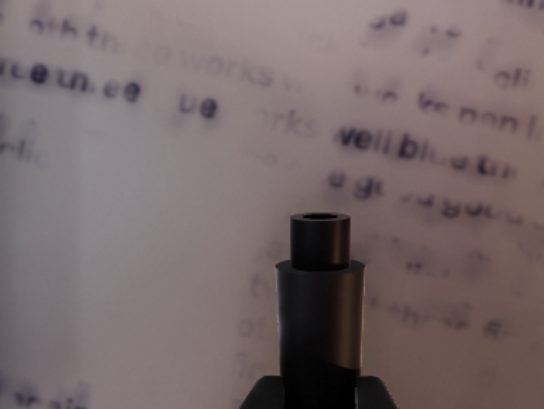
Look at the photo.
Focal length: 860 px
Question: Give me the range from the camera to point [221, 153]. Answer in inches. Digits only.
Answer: 5.7

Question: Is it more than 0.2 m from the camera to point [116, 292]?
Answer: nope

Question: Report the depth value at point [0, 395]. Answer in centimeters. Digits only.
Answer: 15.2

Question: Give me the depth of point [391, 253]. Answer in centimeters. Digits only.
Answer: 14.4

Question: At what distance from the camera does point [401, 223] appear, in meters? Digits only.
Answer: 0.143

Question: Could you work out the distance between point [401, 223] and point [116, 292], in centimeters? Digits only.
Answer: 5.0

